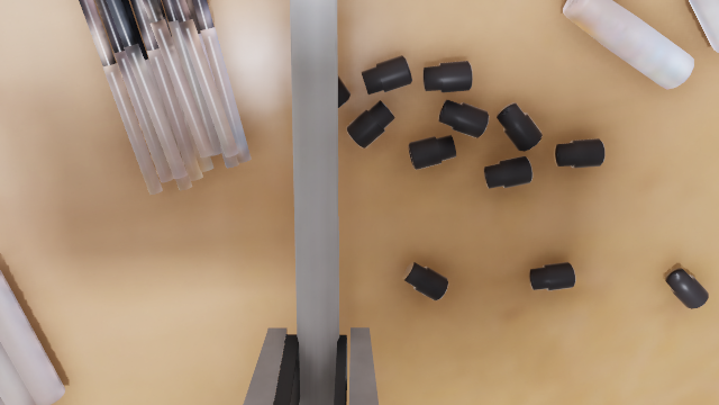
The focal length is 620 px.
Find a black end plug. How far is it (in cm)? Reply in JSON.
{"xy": [419, 154], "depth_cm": 17.1}
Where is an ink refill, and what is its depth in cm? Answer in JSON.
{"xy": [130, 46], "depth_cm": 15.8}
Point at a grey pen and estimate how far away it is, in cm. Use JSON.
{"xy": [321, 111], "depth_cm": 11.8}
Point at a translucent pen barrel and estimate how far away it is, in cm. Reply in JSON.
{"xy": [47, 390], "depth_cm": 19.1}
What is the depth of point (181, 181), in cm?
17.4
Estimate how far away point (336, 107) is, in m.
0.121
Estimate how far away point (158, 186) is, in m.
0.176
